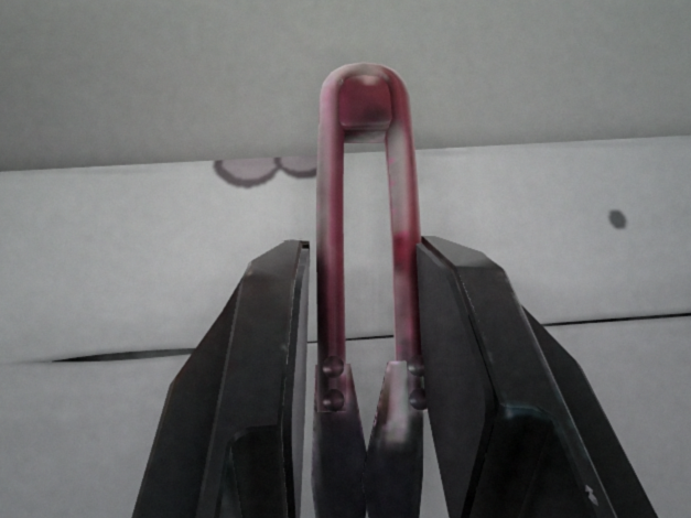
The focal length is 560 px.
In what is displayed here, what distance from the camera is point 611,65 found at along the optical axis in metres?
0.16

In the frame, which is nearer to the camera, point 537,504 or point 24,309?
point 537,504

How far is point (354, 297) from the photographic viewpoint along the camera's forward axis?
129 millimetres

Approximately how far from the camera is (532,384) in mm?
61

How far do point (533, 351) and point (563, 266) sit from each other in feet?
0.25

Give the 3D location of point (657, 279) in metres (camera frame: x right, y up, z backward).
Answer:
(0.074, -0.005, -0.134)

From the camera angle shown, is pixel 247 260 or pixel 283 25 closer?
pixel 247 260

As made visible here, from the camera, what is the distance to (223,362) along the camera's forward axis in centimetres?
7.3

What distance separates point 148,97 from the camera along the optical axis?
154 millimetres

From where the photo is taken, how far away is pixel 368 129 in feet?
0.37

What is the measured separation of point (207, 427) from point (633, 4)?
6.93 inches

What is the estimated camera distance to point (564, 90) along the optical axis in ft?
0.52

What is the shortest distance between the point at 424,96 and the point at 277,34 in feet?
0.15

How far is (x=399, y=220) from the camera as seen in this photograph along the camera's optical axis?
0.11 meters

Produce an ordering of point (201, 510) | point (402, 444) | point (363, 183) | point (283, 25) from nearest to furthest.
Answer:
point (201, 510) < point (402, 444) < point (363, 183) < point (283, 25)

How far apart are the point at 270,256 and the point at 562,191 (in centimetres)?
8.6

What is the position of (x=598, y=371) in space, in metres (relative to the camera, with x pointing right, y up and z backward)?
(0.057, -0.026, -0.127)
